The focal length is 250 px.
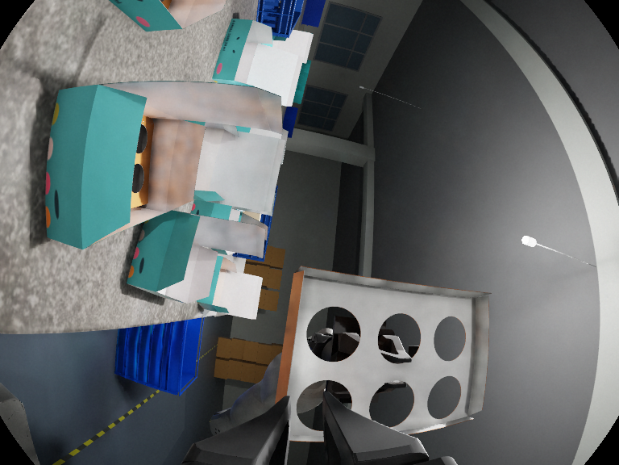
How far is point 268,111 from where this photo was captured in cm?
21.5

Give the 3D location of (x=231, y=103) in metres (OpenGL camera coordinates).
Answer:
(-0.073, 0.121, -0.204)

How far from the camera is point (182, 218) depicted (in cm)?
39.4

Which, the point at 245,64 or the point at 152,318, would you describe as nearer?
the point at 152,318

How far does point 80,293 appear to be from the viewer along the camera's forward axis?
8.35 inches

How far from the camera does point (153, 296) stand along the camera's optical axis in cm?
45.1

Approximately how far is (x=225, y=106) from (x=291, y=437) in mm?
294

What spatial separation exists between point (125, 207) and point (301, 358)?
0.637 feet

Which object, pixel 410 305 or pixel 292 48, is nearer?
pixel 410 305

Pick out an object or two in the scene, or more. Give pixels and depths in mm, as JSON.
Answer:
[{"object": "white holed insert", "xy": [363, 372], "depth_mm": 168}, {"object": "teal box", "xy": [168, 273], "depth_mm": 355}, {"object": "blue ribbed crate", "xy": [167, 344], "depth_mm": 1165}]

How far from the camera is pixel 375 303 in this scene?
0.626 ft

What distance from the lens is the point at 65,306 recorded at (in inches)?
7.16

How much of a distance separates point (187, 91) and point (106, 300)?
31.8 centimetres

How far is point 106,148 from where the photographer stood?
15.2cm

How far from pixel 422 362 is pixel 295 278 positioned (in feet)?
0.437

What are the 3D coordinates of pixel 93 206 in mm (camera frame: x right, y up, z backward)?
(-189, 23, -159)

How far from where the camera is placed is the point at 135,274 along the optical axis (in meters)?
0.344

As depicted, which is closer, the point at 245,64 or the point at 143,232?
the point at 143,232
